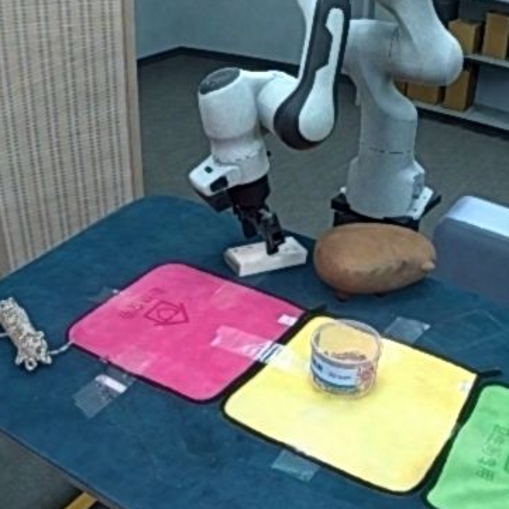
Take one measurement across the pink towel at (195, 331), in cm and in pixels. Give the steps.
True size: about 36.0 cm
Opposite edges: (72, 347), (302, 319)
Size in the image = sqrt((302 - 72)^2 + (347 - 319)^2) = 232 px
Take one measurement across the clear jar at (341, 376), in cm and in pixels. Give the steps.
True size: about 9.0 cm
Opposite edges: (310, 372), (374, 381)
Size in the image = sqrt((374 - 310)^2 + (381 - 372)^2) = 65 px
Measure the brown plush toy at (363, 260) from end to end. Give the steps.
True size: about 20.8 cm
Opposite edges: (314, 266), (435, 252)
Size in the image = sqrt((435 - 314)^2 + (266 - 252)^2) = 122 px
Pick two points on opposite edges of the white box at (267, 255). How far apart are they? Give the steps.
True size: about 14.2 cm
Opposite edges: (228, 263), (305, 248)
Size in the image = sqrt((305 - 228)^2 + (263 - 248)^2) = 78 px
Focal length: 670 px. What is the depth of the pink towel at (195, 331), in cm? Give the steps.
Distance from the camera = focal length * true size / size in the image = 670 * 36.0 / 232 = 104.0 cm
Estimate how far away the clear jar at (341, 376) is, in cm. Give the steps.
Distance from the camera = focal length * true size / size in the image = 670 * 9.0 / 65 = 92.8 cm
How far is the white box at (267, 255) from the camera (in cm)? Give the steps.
Distance from the camera = focal length * true size / size in the image = 670 * 14.2 / 78 = 122.0 cm
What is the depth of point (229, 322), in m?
1.048
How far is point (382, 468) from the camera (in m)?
0.807
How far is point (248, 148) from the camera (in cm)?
102.9
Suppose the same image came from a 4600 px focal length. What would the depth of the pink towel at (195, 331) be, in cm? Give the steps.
Distance from the camera = focal length * true size / size in the image = 4600 * 36.0 / 232 = 713.8 cm
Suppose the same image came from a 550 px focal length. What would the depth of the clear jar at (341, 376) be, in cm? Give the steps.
Distance from the camera = focal length * true size / size in the image = 550 * 9.0 / 65 = 76.2 cm
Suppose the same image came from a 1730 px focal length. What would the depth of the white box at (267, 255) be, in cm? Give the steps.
Distance from the camera = focal length * true size / size in the image = 1730 * 14.2 / 78 = 314.9 cm
